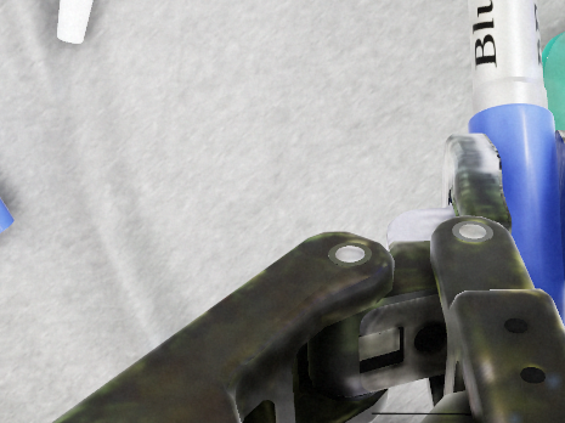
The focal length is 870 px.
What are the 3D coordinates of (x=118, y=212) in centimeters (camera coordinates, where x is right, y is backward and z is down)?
(-5.7, -30.6, 0.0)

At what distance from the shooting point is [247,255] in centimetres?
32.1

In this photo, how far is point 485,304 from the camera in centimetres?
10.1

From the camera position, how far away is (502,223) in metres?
0.134

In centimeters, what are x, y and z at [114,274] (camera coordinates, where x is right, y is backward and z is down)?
(-5.9, -30.8, 2.2)

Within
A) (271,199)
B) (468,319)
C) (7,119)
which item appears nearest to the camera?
(468,319)

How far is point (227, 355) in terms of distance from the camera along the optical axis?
0.332 feet

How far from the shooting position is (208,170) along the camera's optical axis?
1.014ft

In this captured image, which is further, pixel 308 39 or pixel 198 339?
pixel 308 39

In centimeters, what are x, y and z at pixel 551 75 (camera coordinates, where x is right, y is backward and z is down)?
(9.4, -30.3, -4.8)

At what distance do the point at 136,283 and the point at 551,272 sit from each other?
0.618 feet

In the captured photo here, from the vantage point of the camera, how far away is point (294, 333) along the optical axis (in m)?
0.108

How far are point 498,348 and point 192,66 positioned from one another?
8.69 inches

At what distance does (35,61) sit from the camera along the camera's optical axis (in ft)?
0.939

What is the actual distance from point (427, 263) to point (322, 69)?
0.185 m

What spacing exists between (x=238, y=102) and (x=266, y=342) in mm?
207

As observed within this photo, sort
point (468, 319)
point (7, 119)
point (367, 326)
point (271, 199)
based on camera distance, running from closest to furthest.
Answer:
1. point (468, 319)
2. point (367, 326)
3. point (7, 119)
4. point (271, 199)

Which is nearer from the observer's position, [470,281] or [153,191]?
[470,281]

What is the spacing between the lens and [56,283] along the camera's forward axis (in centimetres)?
31.2

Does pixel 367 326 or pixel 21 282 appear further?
pixel 21 282

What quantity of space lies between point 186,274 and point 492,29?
0.586 feet

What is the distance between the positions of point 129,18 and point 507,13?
0.512 feet

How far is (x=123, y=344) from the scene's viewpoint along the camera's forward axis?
31.9 cm
